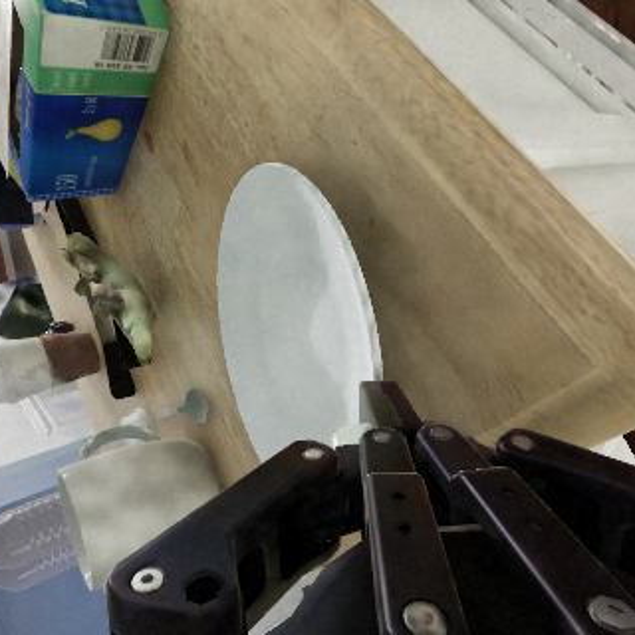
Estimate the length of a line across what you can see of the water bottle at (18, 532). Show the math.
True size ≈ 6.0 cm
Endpoints: (9, 510), (30, 561)
Apparent size = √((30 - 9)² + (561 - 510)²) = 55 px
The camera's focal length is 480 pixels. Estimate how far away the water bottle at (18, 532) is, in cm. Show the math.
Depth = focal length × true size / apparent size = 480 × 6.0 / 55 = 52.4 cm
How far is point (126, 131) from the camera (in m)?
0.379
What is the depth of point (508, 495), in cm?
9.0
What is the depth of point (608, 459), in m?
0.106
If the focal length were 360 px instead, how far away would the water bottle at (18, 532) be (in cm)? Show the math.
Depth = focal length × true size / apparent size = 360 × 6.0 / 55 = 39.3 cm
